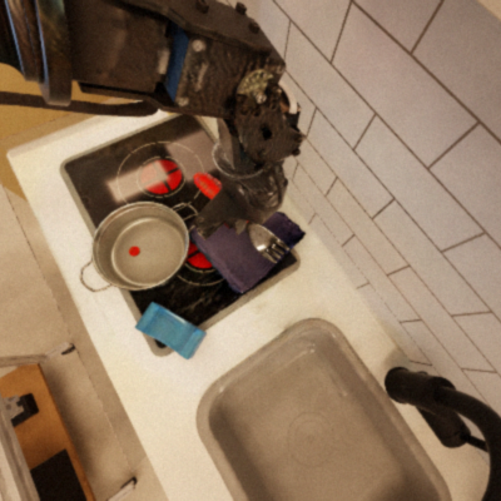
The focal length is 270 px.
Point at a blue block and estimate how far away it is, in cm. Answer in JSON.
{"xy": [172, 335], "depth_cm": 27.5}
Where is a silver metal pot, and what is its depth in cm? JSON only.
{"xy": [138, 273], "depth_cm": 30.7}
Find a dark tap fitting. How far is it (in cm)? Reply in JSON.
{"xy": [464, 437], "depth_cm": 23.7}
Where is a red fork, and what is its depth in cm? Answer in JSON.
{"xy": [256, 231], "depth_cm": 28.4}
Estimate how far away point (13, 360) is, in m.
0.699
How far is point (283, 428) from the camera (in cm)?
33.3
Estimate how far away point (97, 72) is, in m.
0.091
